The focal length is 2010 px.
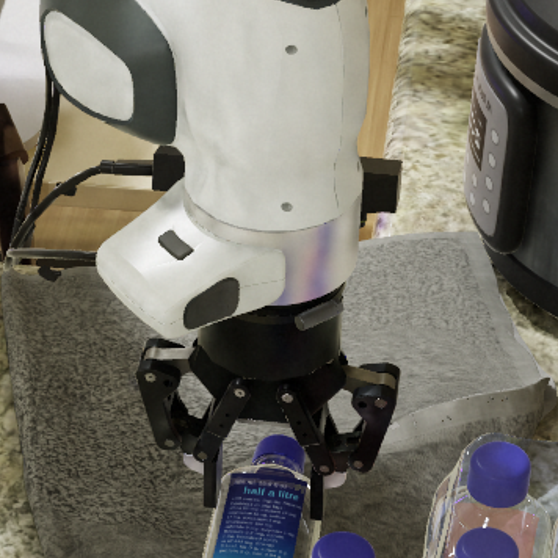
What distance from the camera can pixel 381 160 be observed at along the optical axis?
1.093 metres

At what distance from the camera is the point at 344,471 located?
109.8cm

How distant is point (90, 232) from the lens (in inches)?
111.88

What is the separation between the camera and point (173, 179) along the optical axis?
1.077 meters

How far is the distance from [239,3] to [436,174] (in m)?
0.630

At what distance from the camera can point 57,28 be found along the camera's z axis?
977 millimetres

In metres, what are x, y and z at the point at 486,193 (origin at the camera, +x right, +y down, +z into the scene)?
(0.139, -0.057, 1.353)

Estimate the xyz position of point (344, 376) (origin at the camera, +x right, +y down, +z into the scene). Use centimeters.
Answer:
(3.4, 5.1, 105.6)

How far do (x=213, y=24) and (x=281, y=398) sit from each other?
23.5 cm

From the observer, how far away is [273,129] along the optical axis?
3.023 feet

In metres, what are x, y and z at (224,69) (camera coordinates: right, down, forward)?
(-0.024, -0.094, 0.912)

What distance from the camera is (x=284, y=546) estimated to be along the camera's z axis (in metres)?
1.102

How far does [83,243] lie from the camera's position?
282.2 cm

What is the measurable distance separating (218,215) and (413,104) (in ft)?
2.101

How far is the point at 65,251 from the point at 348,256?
15.4 cm

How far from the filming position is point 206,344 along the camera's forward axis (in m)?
1.038
